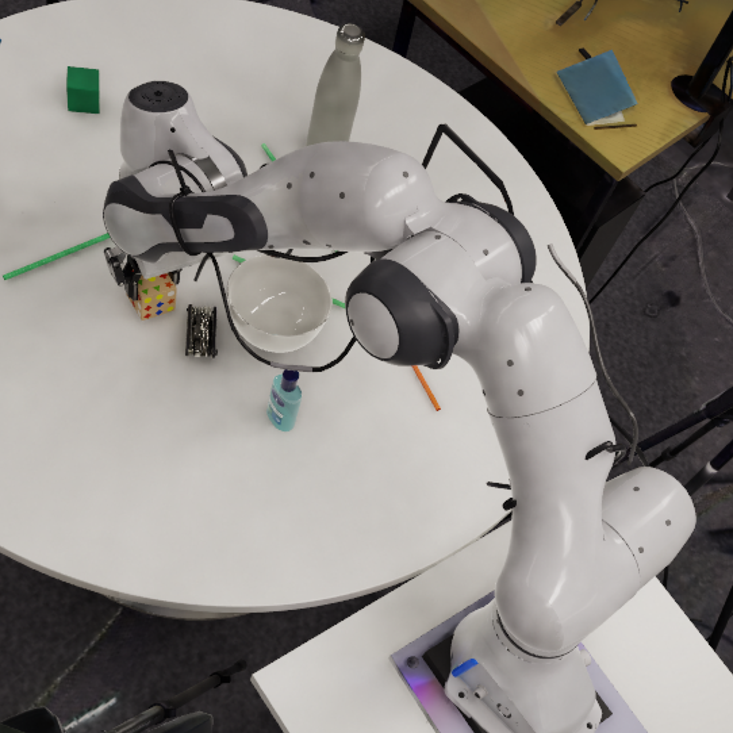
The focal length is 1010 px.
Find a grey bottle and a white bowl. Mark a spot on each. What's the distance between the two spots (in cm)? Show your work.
Grey bottle: at (346, 76), depth ≈ 156.3 cm
White bowl: at (290, 322), depth ≈ 154.3 cm
Difference in the image plane ≈ 39.5 cm
Depth difference = 156.3 - 154.3 = 2.0 cm
Total distance = sqrt(difference in the image plane^2 + depth difference^2) = sqrt(39.5^2 + 2.0^2) = 39.6 cm
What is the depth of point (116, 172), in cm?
161.0
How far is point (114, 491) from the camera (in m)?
1.35
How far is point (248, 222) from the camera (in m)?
1.05
